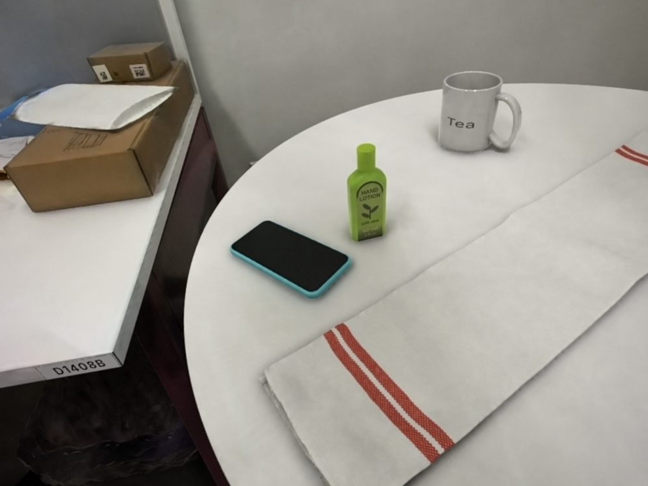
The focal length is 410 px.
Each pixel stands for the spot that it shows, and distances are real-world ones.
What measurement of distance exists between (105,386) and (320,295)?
2.494 feet

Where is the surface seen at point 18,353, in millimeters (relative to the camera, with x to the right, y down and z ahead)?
(-309, 111, 410)

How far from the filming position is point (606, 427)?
0.30m

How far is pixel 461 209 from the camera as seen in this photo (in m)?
0.52

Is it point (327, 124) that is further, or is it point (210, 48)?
point (210, 48)

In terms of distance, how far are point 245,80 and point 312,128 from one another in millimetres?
368

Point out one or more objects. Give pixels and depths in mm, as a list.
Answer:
- small brown cardboard box (117, 67): 792 mm
- white mug (475, 113): 581 mm
- white envelope (112, 109): 640 mm
- phone (310, 278): 434 mm
- green bottle (367, 185): 437 mm
- white towel (423, 371): 344 mm

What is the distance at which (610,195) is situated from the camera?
19.83 inches

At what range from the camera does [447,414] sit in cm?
31.3

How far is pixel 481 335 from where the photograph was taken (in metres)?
0.36

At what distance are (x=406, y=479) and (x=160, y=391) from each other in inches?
33.52

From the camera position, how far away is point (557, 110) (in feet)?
2.33

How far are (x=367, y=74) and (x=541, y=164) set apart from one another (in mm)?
587

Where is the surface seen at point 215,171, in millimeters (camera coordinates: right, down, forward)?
(-292, -192, 1085)

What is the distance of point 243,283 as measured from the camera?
0.45 m

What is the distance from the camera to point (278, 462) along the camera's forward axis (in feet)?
1.00

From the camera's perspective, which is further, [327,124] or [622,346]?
[327,124]

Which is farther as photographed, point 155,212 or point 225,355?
point 155,212
